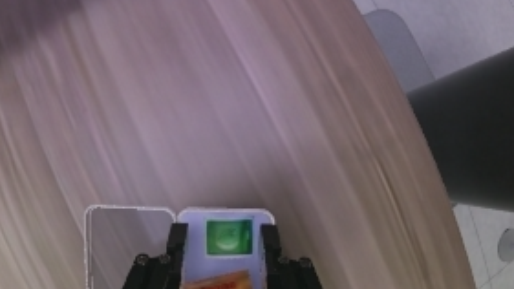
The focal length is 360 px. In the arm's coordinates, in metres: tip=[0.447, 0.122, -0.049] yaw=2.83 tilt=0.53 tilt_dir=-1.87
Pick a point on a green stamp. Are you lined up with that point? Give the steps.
Green stamp: pixel (218, 244)
Where the gripper would land: (223, 227)
Offset right in the image ≈ -0.003 m
Offset up in the image ≈ -0.010 m
Image right, in the arm's axes = (cos(yaw), sin(yaw)) = (cos(2.83), sin(2.83)) = (-0.952, 0.307)
Image up, in the arm's axes = (-sin(yaw), cos(yaw)) = (-0.307, -0.952)
Move = offset right · image right + offset up · image up = -0.003 · (-0.952, 0.307) + (-0.010) · (-0.307, -0.952) = (0.006, 0.009) m
New position = tip + move = (0.447, 0.122) + (0.006, 0.009) = (0.453, 0.131) m
Distance to move = √(0.006² + 0.009²) = 0.011 m
Lined up (within 0.02 m)? 0.011 < 0.02, so yes
